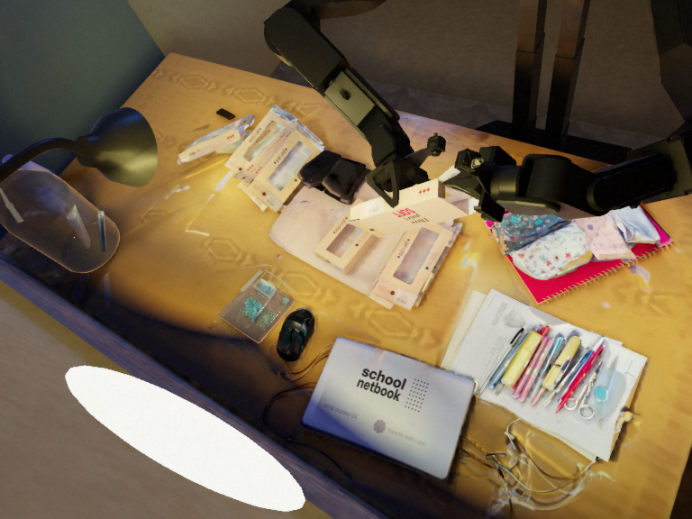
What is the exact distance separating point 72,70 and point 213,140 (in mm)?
858

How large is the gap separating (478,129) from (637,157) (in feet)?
4.07

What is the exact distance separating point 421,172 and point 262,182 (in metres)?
0.49

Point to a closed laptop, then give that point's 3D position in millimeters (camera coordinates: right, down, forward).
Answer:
(422,422), at (146, 311, 949)

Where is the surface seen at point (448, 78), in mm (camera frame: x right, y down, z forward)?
(504, -890, 2445)

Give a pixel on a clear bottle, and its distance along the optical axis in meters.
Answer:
(82, 235), 1.280 meters

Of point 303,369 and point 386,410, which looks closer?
point 386,410

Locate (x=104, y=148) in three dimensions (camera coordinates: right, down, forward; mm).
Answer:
(-351, -162, 722)

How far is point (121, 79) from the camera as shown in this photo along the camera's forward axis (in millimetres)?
2030

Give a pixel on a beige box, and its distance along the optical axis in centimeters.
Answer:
(196,145), 142.7 centimeters

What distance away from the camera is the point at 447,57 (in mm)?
2518

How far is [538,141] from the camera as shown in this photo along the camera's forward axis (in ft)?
6.07

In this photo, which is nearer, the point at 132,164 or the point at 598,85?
the point at 132,164

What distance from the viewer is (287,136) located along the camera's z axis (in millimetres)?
1317

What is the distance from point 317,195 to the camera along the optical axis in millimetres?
1304

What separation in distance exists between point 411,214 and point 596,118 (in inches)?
64.54

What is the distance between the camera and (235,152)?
1360mm

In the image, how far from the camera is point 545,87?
2.27 metres

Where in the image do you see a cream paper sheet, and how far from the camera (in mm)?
(471, 310), 1059 mm

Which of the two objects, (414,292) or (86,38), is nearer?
(414,292)

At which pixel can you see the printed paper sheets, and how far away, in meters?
(504,323), 1.026 meters

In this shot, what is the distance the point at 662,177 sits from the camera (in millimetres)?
703

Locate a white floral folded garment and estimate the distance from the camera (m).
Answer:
(558,245), 0.976 m
